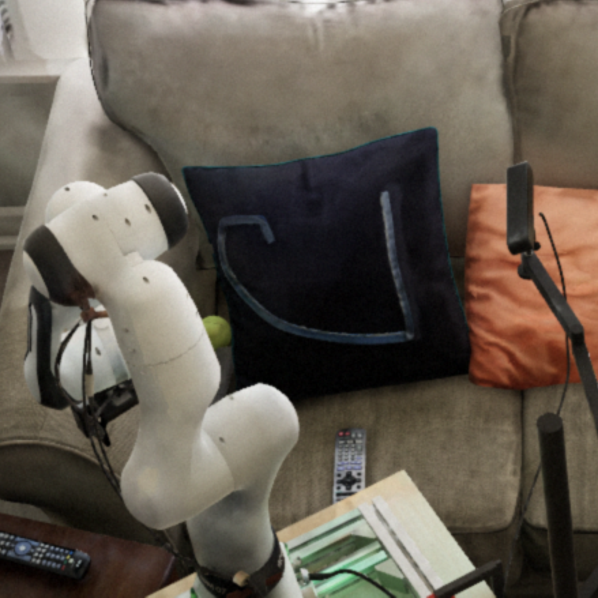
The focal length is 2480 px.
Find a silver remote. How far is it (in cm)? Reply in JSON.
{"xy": [348, 481], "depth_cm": 400.6}
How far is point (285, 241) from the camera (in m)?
4.061
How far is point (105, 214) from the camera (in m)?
3.102
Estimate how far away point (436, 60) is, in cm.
414.2
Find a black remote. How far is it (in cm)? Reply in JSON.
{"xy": [56, 561], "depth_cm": 379.7}
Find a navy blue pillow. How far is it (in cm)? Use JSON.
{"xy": [380, 282], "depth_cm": 406.3}
